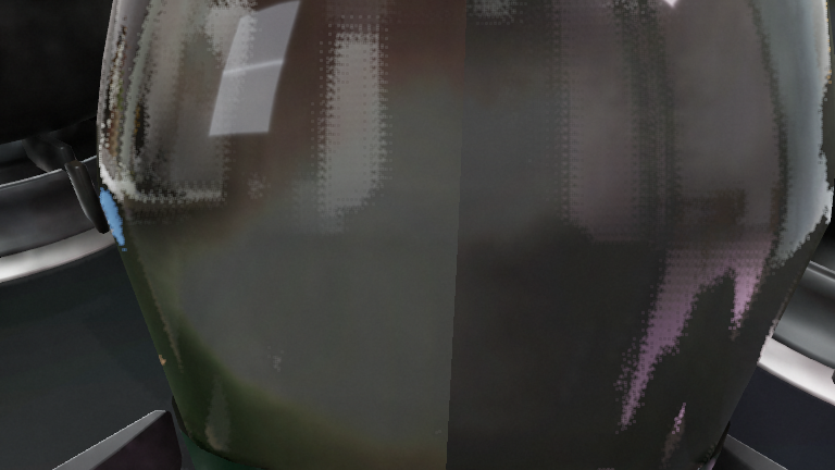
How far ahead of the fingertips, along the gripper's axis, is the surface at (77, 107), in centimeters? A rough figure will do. 19 cm
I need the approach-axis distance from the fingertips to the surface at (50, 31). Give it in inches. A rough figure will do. 7 in
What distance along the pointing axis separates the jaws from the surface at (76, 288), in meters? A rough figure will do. 0.15 m
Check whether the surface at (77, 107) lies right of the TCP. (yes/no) no
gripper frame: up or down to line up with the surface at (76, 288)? down
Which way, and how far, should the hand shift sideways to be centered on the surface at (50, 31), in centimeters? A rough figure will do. left: 17 cm
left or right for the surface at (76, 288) left
